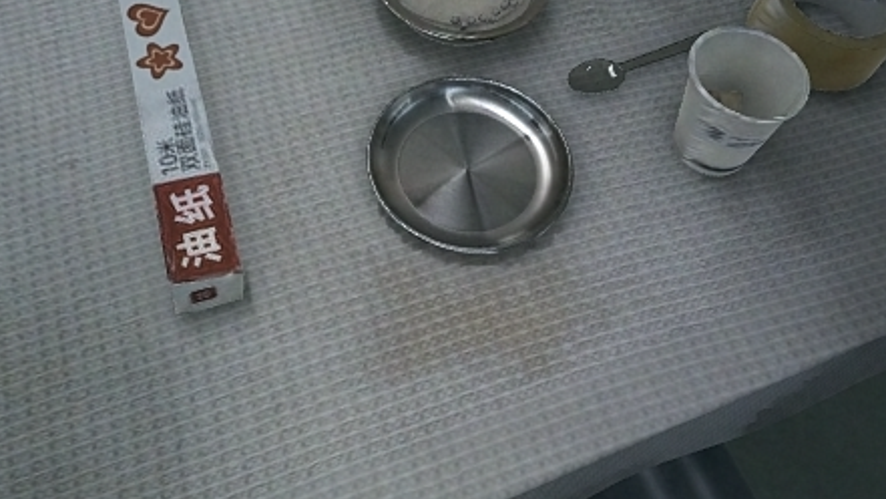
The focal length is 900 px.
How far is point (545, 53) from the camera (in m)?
0.682
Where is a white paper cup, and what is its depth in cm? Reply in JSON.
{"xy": [748, 55], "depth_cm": 60.8}
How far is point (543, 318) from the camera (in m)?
0.565
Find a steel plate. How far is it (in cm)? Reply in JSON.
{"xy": [426, 163], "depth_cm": 62.4}
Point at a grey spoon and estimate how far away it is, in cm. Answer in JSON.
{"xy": [579, 81], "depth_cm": 66.3}
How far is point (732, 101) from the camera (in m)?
0.614
